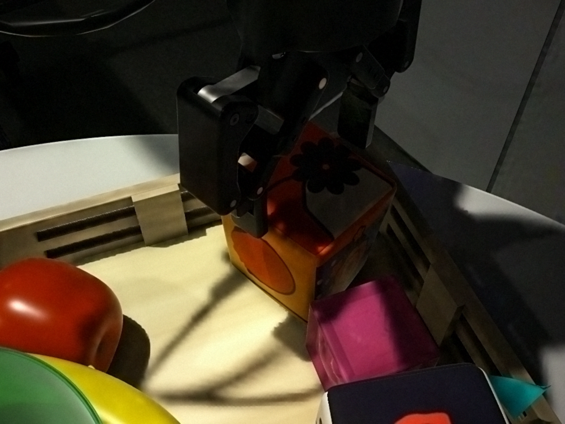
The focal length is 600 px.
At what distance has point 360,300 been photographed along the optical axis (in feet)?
1.105

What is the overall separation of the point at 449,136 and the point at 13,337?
1172 millimetres

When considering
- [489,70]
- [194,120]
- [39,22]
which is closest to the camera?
[39,22]

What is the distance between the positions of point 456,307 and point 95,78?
1.538 m

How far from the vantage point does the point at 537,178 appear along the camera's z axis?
46.46 inches

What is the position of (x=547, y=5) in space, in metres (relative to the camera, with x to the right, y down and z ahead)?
(0.433, -0.337, 0.986)

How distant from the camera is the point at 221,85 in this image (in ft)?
0.798

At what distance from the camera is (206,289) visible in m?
0.397

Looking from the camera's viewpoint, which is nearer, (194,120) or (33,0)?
(194,120)

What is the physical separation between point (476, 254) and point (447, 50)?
35.22 inches

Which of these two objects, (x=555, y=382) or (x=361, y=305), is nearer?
(x=361, y=305)

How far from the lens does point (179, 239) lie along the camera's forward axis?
1.388 ft

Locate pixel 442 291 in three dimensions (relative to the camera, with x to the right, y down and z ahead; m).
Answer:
(0.092, 0.045, 0.346)

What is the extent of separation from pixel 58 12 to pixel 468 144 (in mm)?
1328

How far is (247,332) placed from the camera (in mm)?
378

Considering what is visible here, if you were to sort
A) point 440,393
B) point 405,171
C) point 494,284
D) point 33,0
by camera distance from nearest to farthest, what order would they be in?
point 440,393 → point 494,284 → point 405,171 → point 33,0

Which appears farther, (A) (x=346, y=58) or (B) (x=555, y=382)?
(B) (x=555, y=382)

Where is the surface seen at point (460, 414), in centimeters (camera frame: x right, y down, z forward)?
(7.8, 8.8, 26.3)

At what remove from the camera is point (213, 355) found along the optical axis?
36.8 cm

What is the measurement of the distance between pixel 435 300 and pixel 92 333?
7.69 inches

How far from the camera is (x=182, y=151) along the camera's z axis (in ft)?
0.855

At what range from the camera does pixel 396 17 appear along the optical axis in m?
0.242

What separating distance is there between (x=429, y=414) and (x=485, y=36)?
100.2 centimetres
